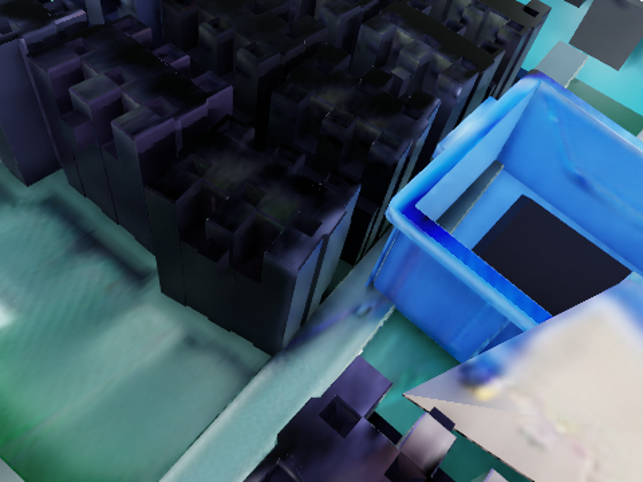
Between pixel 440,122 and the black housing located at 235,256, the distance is twenty-three centimetres.
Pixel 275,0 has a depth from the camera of forty-five centimetres.
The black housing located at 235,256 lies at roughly thirty-three centimetres from the camera.
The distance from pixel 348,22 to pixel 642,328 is thirty-four centimetres.
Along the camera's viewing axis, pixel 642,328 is twenty-nine centimetres out.
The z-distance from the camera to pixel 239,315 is thirty-eight centimetres.
